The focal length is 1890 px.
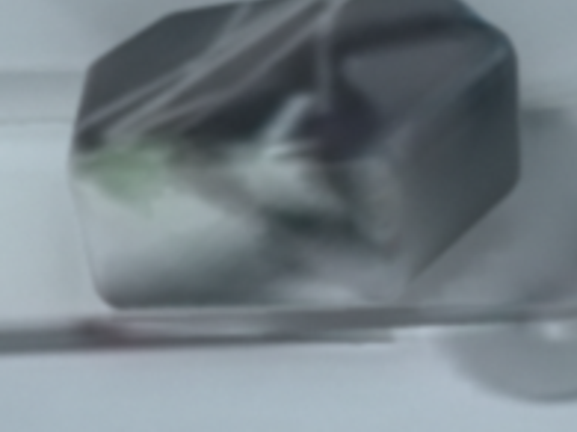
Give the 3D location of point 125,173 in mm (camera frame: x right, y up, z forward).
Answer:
(-16, 4, 181)

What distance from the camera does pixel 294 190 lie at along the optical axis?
178 millimetres

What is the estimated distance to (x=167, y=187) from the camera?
0.180 meters

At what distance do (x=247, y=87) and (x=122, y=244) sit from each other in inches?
0.78

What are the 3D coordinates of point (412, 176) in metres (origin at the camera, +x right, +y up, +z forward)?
(0.012, 0.004, 0.180)

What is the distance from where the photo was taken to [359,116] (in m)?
0.181

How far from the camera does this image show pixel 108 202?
182 mm

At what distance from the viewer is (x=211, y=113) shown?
0.185 m

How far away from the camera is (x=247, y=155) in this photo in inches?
7.06

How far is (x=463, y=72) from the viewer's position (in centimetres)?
18.4

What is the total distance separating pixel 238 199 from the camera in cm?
18.0
